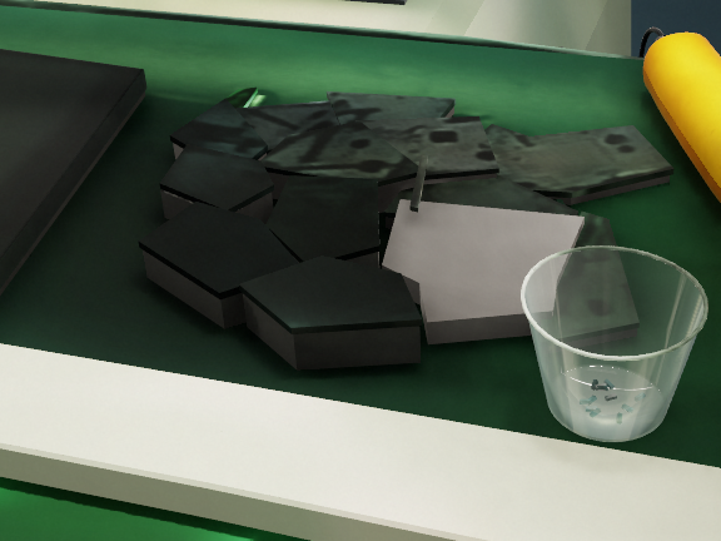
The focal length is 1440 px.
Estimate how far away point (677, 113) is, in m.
0.65
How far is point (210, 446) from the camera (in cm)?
52.2
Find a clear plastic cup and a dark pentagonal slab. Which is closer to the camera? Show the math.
Clear plastic cup: pixel (611, 297), depth ≈ 53.3 cm
Dark pentagonal slab: pixel (302, 204), depth ≈ 62.1 cm
Compare the depths: 53.3 < 62.1
Answer: clear plastic cup
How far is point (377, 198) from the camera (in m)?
0.62
